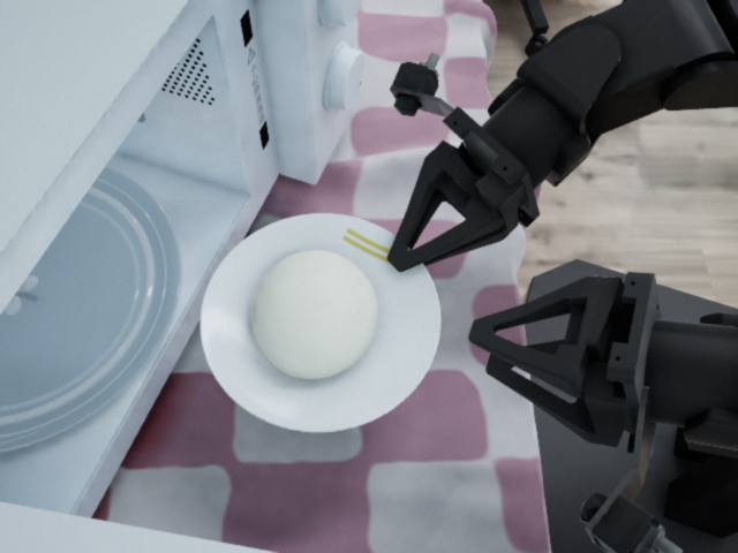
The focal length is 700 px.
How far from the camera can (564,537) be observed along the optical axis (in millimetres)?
966

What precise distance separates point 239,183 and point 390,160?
138 mm

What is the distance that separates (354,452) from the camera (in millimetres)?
507

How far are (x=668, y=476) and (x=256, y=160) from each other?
0.790m

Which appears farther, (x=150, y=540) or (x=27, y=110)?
(x=27, y=110)

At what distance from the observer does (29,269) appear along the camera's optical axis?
319 mm

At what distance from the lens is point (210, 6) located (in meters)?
0.401

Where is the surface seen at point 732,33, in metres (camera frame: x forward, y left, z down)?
(0.456, -0.236, -0.157)

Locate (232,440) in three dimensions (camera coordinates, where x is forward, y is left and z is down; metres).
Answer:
(0.510, 0.099, 0.119)

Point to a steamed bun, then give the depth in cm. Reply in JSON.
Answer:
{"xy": [308, 295], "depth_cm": 44.1}

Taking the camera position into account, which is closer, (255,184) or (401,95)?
(401,95)

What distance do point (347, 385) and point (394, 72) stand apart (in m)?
0.363

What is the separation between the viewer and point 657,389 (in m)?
0.362

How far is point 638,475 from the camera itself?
13.92 inches

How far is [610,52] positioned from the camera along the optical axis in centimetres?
43.8

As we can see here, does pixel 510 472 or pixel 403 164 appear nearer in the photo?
pixel 510 472

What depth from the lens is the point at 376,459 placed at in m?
0.505

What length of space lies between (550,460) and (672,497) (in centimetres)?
16.8
